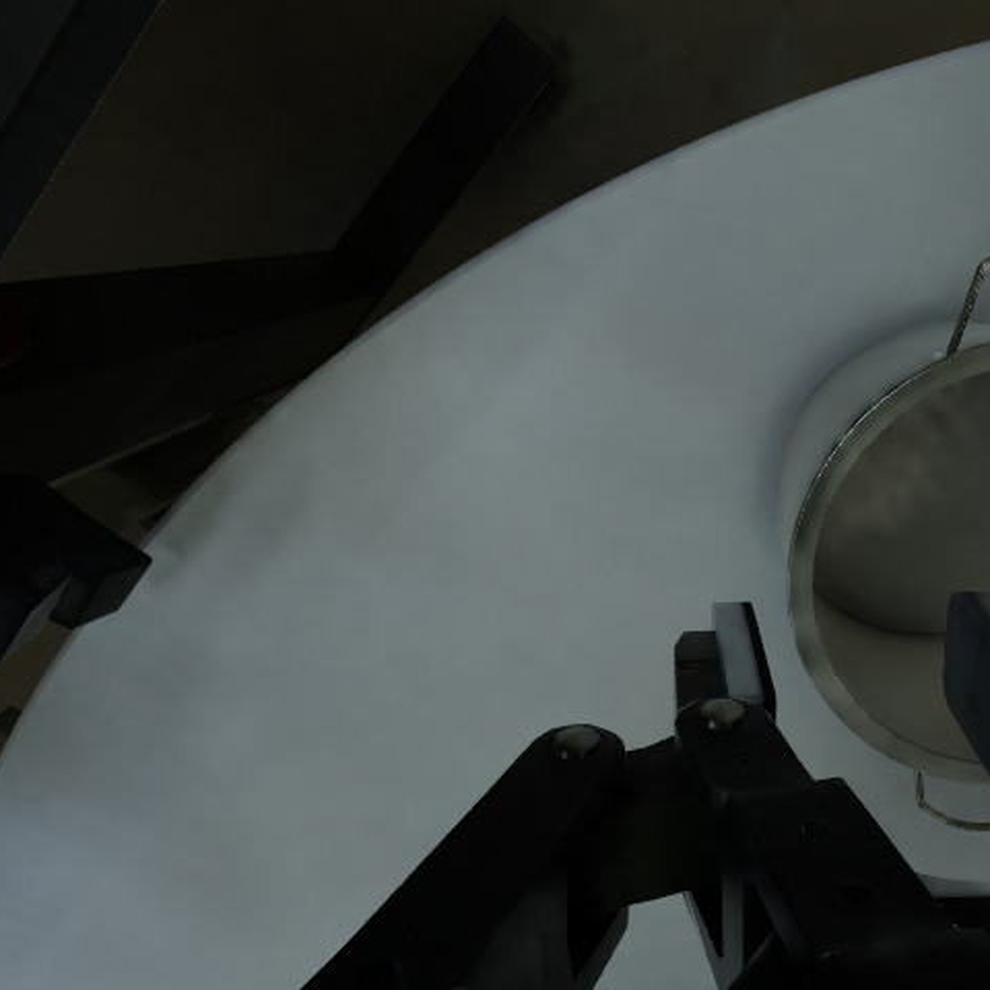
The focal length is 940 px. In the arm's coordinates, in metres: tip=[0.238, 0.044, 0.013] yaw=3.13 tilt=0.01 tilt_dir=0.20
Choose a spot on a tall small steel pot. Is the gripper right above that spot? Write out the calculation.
Tall small steel pot: pixel (887, 454)
Going straight down, the gripper lands at: (777, 490)
Gap right in the picture ≈ 0.029 m
Gap up in the picture ≈ 0.009 m
Picture right, in the arm's axes = (cos(yaw), sin(yaw)) = (cos(3.13), sin(3.13)) = (-1.000, 0.012)
Picture up, in the arm's axes = (-sin(yaw), cos(yaw)) = (-0.012, -1.000)
Move = gap right · picture right + gap up · picture up = 0.029 · (-1.000, 0.012) + 0.009 · (-0.012, -1.000) = (-0.029, -0.009) m
Goal = tip + move = (0.238, 0.044) + (-0.029, -0.009) = (0.209, 0.035) m
Length of the move = √((-0.029)² + (-0.009)²) = 0.030 m
Lined up (within 0.02 m)? 0.030 ≥ 0.02, so no
